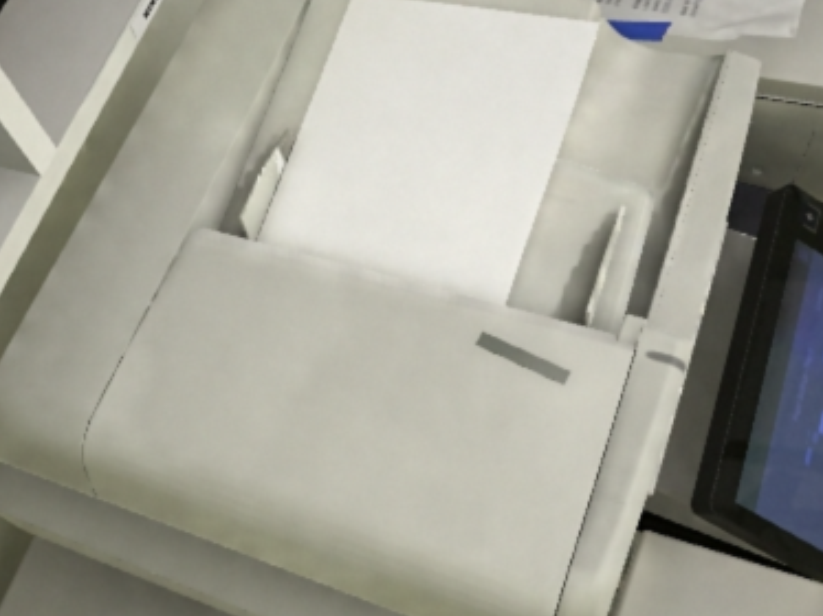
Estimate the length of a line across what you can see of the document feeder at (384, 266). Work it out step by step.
Actual span ≈ 47.5 cm
Opposite edges: (110, 166), (684, 376)
Apparent span = √((684 − 110)² + (376 − 166)²) = 611 px
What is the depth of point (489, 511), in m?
0.629
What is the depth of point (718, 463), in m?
0.703
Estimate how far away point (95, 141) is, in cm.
107.1
